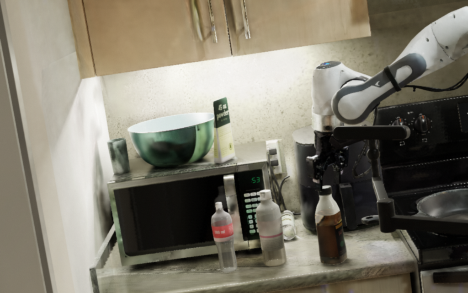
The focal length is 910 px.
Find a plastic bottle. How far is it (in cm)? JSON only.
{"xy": [226, 239], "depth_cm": 255.5}
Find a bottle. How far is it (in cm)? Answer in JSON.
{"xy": [274, 258], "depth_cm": 256.2}
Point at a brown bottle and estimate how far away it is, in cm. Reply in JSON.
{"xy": [337, 247], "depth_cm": 249.9}
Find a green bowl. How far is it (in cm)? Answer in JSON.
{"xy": [159, 144], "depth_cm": 269.1}
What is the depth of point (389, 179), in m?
2.896
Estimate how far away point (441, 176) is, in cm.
289.3
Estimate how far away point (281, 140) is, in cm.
300.9
